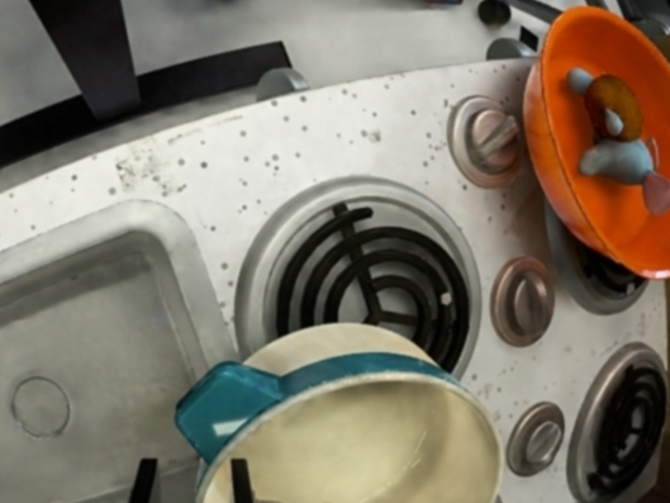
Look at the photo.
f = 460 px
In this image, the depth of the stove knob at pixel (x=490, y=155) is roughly 24.1 cm.
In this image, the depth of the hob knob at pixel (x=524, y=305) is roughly 25.5 cm.
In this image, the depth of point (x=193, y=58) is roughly 74.5 cm.
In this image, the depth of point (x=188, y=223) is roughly 20.1 cm.
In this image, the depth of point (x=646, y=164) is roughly 23.4 cm.
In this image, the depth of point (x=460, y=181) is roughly 25.2 cm.
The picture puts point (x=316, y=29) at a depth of 82.4 cm.
